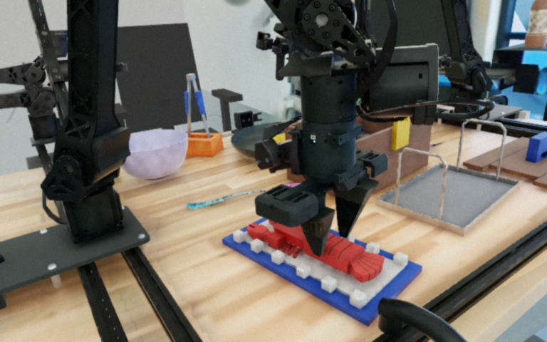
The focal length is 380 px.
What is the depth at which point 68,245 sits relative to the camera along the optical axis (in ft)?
1.637

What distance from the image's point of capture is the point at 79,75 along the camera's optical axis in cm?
43.0

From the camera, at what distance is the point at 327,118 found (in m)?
0.372

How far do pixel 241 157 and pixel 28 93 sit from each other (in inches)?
22.46

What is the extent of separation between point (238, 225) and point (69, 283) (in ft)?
0.764

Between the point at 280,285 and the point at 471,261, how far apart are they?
0.234m

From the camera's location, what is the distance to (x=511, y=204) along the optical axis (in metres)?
0.585

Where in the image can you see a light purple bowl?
[147, 149]

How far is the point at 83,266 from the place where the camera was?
470 millimetres

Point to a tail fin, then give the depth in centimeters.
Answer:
[358, 269], 41.0 centimeters

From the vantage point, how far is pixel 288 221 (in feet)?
1.156

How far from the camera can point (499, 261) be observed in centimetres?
43.1

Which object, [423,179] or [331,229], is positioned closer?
[331,229]

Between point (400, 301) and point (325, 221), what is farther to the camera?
point (325, 221)

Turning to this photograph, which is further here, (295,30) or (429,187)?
(429,187)

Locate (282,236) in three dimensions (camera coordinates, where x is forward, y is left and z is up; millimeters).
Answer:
(487, -11, -84)

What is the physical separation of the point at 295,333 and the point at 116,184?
0.524 m

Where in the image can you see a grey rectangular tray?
(426,192)

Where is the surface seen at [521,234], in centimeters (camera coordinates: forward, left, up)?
(50.7, -33.2, -8.5)

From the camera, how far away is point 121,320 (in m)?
0.400
